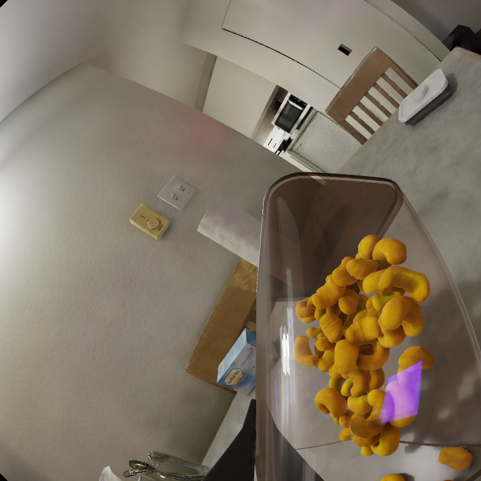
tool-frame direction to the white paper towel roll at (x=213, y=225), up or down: up
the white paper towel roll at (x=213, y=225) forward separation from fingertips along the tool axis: 35 centimeters
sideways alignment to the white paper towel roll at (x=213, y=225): left: 8 centimeters
